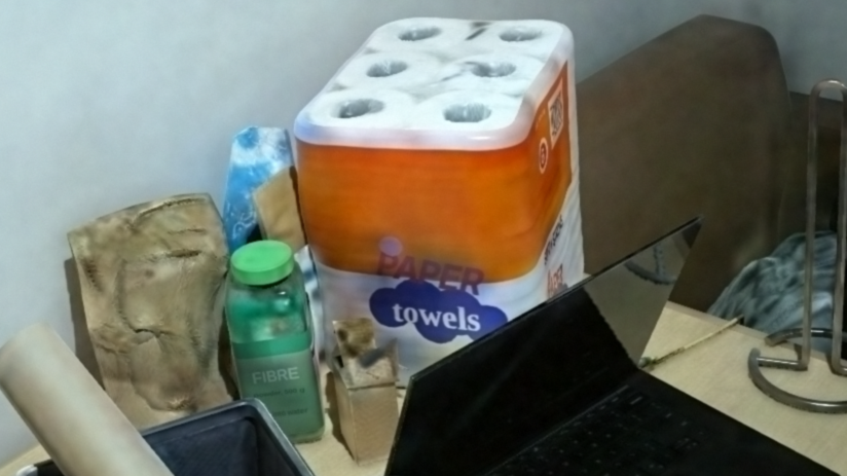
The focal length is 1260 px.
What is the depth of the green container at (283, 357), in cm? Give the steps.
Actual size ≈ 8.7 cm
Edge pixels: (232, 350), (315, 335)
Apparent size = √((315 − 232)² + (350 − 335)²) = 84 px
Depth = focal length × actual size / apparent size = 1260 × 8.7 / 84 = 130.5 cm
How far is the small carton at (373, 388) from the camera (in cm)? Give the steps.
Actual size ≈ 13.6 cm
Edge pixels: (364, 317), (383, 459)
Apparent size = √((383 − 364)² + (459 − 317)²) = 143 px
Depth = focal length × actual size / apparent size = 1260 × 13.6 / 143 = 119.8 cm
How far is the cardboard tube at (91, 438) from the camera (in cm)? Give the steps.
Actual size ≈ 4.5 cm
Edge pixels: (57, 467), (123, 413)
Apparent size = √((123 − 57)² + (467 − 413)²) = 85 px
Depth = focal length × actual size / apparent size = 1260 × 4.5 / 85 = 66.7 cm
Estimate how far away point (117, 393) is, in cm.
128.8
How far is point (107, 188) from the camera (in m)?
1.33
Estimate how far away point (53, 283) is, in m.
1.31
